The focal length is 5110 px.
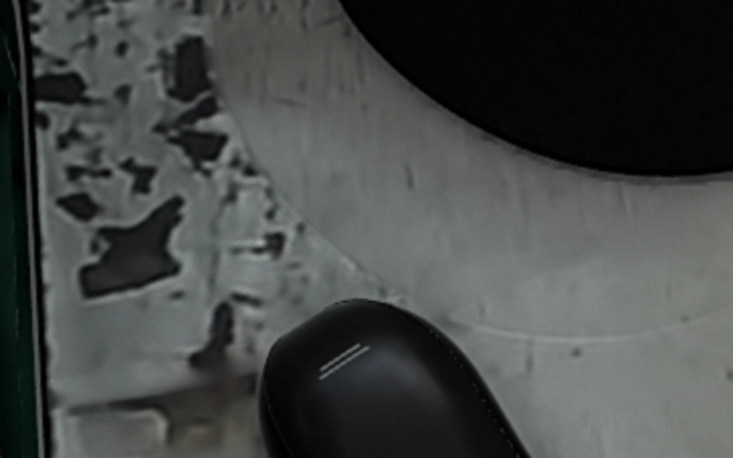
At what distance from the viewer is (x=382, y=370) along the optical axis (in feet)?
4.275

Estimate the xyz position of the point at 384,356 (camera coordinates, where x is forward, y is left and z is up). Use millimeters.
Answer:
(1305, -5, -32)

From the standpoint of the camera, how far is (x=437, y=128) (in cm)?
136.1

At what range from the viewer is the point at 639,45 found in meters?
1.361

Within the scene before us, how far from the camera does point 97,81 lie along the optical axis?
1371 mm

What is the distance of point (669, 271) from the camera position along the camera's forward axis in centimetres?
134.5

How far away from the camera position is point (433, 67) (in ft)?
4.470

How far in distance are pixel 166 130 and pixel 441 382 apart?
0.383 feet

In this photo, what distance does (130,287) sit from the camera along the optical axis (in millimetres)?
1352

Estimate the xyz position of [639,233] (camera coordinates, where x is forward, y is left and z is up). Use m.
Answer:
(1.348, -0.072, -0.001)

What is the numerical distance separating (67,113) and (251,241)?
6.2 cm

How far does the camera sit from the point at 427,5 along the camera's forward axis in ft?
4.489

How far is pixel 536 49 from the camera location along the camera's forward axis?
1.362 m

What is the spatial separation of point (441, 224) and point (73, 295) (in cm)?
9.9

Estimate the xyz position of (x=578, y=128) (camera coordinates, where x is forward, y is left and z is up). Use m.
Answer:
(1.354, -0.056, 0.027)
